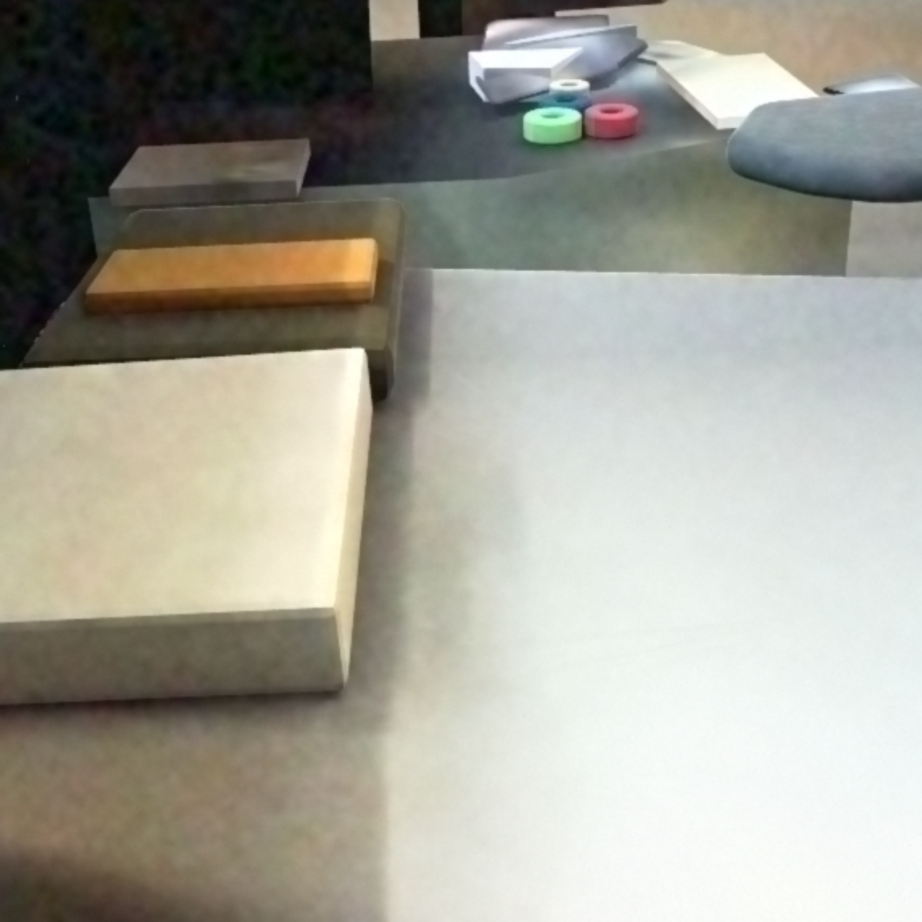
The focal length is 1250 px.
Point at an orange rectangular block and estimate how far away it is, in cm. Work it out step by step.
Location: (345, 284)
Edge pixels: (90, 283), (375, 270)
Size in the image = sqrt((375 - 90)**2 + (283 - 270)**2) = 285 px
Actual size ~ 12.2 cm
Distance from the camera = focal length * actual size / size in the image = 1250 * 12.2 / 285 = 53.5 cm
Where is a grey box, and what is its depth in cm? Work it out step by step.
Location: (195, 182)
Edge pixels: (116, 176), (306, 168)
Size in the image = sqrt((306 - 116)**2 + (176 - 168)**2) = 190 px
Actual size ~ 11.7 cm
Distance from the camera = focal length * actual size / size in the image = 1250 * 11.7 / 190 = 77.0 cm
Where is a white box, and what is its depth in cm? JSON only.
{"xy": [72, 537], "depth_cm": 37.8}
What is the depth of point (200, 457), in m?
0.414
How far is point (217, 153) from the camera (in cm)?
80.2
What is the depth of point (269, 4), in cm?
93.8
